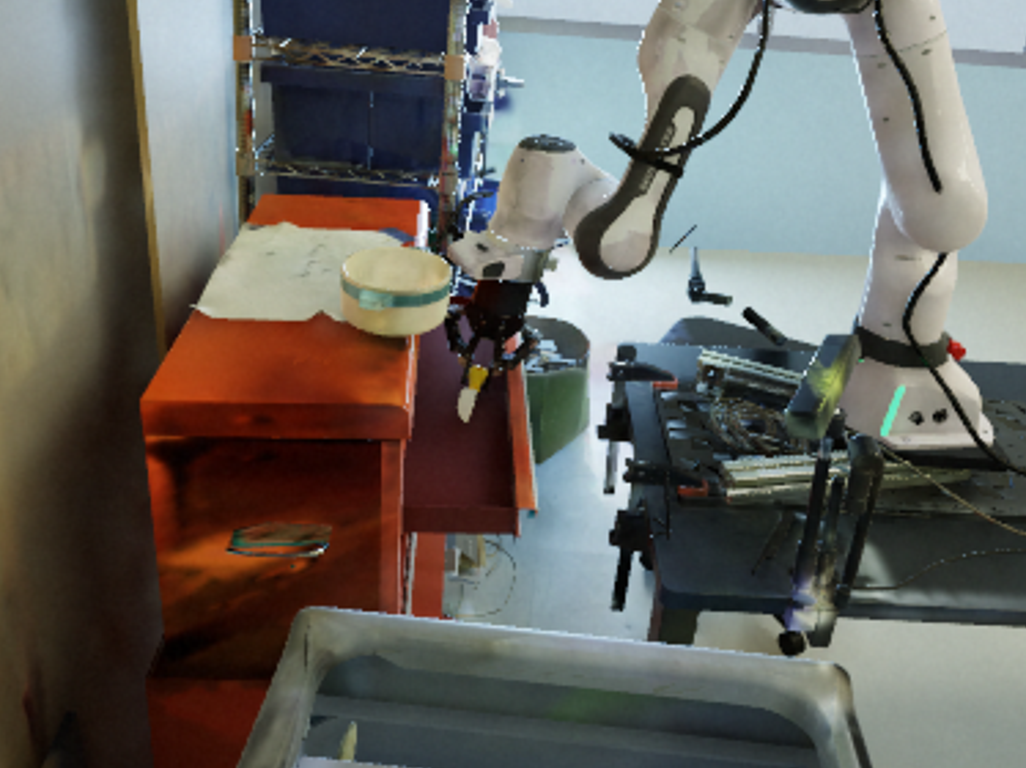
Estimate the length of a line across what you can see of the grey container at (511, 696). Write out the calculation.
Physical span ≈ 49.6 cm
Edge pixels: (266, 696), (853, 696)
Span in the image = 853 − 266 = 587 px
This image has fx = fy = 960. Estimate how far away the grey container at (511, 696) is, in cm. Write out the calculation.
Distance from the camera = focal length × physical span / span in the image = 960 × 49.6 / 587 = 81.1 cm
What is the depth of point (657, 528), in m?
1.173
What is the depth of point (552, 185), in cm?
116.7
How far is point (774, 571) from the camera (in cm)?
111.9
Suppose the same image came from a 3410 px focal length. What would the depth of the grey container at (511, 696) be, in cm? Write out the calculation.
Distance from the camera = focal length × physical span / span in the image = 3410 × 49.6 / 587 = 288.1 cm
